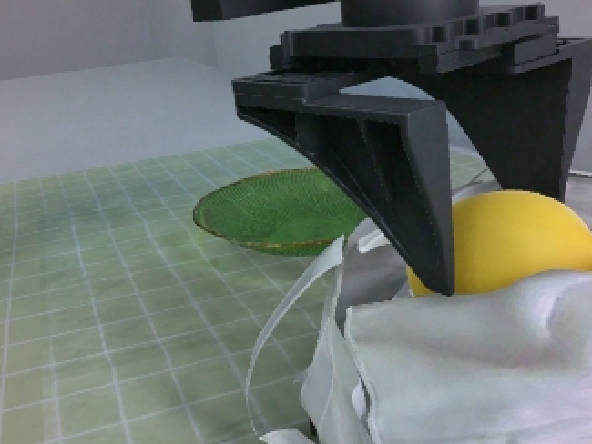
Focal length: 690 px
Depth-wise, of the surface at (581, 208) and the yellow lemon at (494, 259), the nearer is the yellow lemon at (494, 259).
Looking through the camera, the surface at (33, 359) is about 484 mm away.
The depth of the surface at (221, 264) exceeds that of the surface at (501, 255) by 359 mm.
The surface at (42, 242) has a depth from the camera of 723 mm.
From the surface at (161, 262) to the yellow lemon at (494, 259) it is 425 mm.
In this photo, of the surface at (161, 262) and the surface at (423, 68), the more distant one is the surface at (161, 262).
